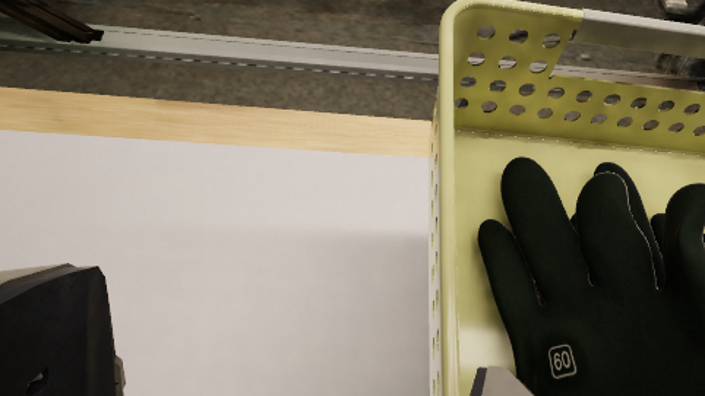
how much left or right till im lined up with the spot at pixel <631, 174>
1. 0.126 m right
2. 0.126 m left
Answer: 1
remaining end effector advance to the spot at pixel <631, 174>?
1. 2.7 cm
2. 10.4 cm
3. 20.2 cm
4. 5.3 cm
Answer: 3
